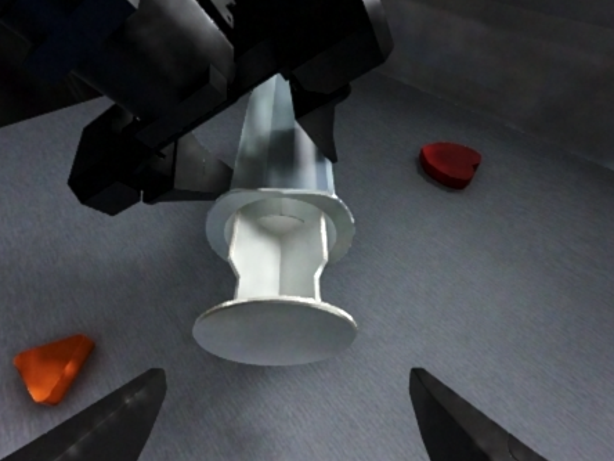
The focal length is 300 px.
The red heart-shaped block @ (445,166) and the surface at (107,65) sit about 292 mm from each other.
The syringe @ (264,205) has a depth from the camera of 177 mm.
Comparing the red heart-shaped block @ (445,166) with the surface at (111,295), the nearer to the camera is the surface at (111,295).
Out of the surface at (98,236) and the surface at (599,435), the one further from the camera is the surface at (98,236).
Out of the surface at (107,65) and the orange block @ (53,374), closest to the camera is the surface at (107,65).
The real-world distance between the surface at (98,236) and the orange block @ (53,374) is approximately 124 mm.
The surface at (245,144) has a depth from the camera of 195 mm.
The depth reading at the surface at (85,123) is 393 mm.
